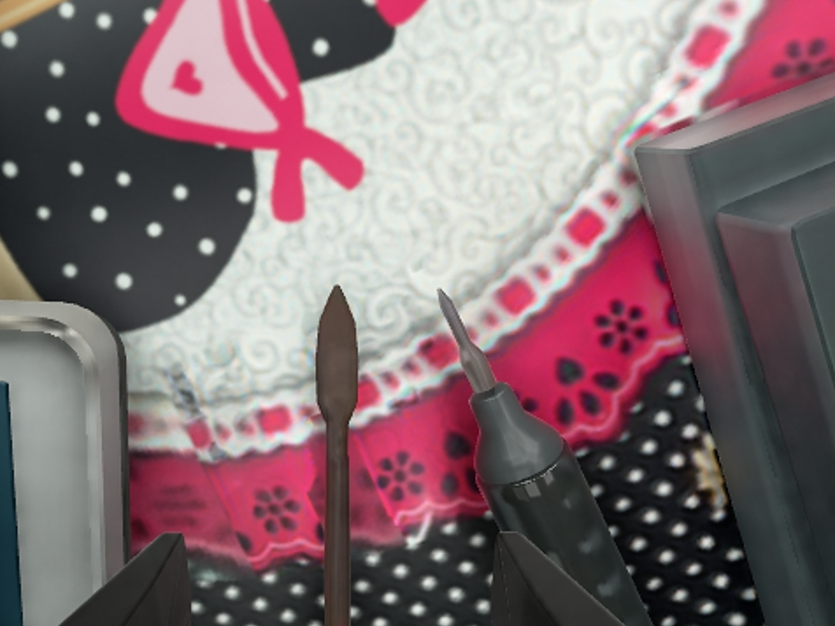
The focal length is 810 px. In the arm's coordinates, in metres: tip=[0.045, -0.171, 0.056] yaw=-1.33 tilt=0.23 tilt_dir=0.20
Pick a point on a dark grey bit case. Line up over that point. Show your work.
Dark grey bit case: pixel (770, 135)
Where the gripper would land: (338, 461)
Error right in the picture ~ 0.061 m
Error up in the picture ~ 0.056 m
Picture right, in the arm's axes = (cos(yaw), sin(yaw)) = (cos(-1.33), sin(-1.33)) = (0.238, -0.971)
Picture up, in the arm's axes = (-sin(yaw), cos(yaw)) = (0.971, 0.238)
Move = error right * picture right + error up * picture up = 0.061 * (0.238, -0.971) + 0.056 * (0.971, 0.238) = (0.069, -0.046) m
Goal = tip + move = (0.045, -0.171) + (0.069, -0.046) = (0.114, -0.217) m
Length of the move = sqrt(0.069**2 + (-0.046)**2) = 0.083 m
Lined up before the move (within 0.02 m)? 0.083 >= 0.02, so no
